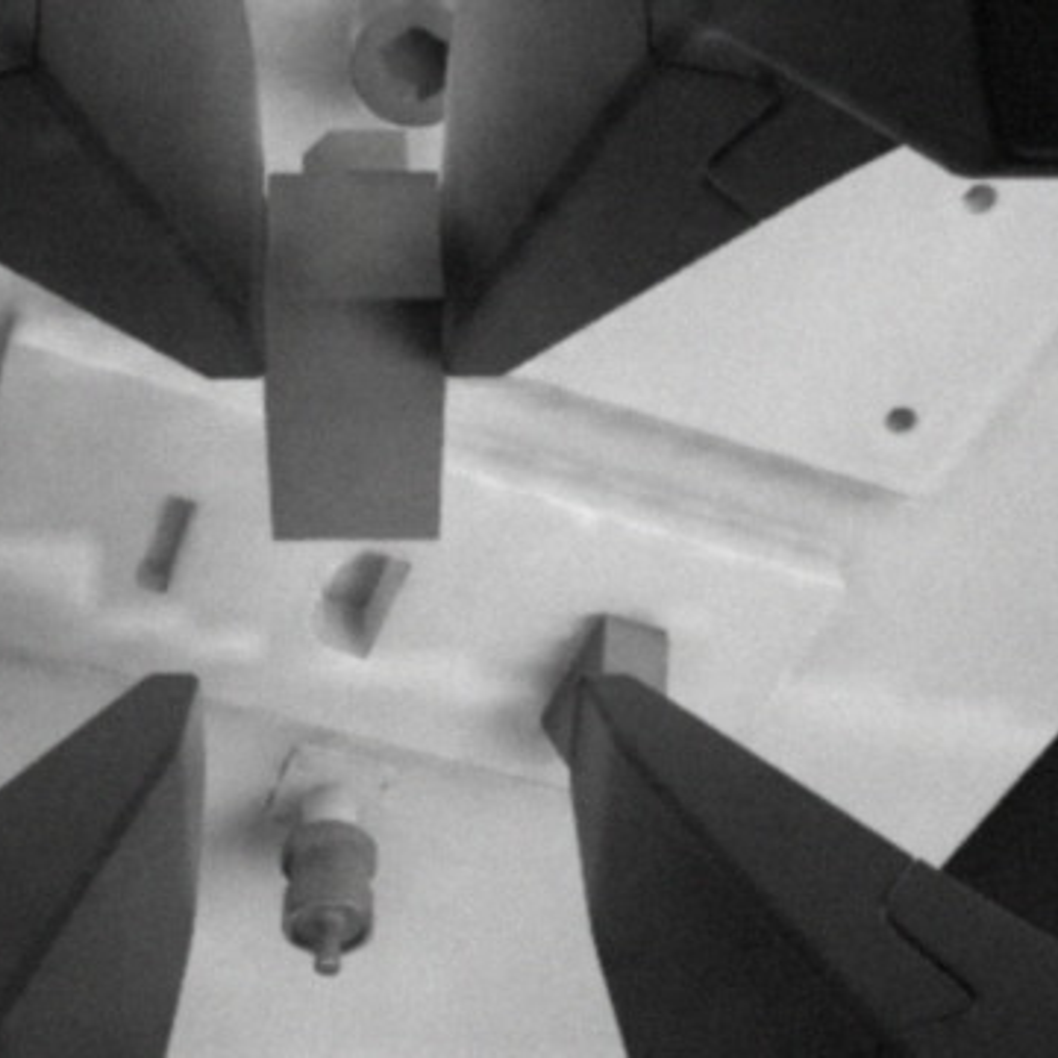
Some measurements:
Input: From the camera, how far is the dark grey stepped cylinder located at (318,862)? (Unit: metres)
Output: 0.232 metres, roughly.
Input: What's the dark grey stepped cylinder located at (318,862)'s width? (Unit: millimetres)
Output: The dark grey stepped cylinder located at (318,862): about 13 millimetres.
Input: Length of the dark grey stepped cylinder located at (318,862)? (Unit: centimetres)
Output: Best guess, 2.3 centimetres.
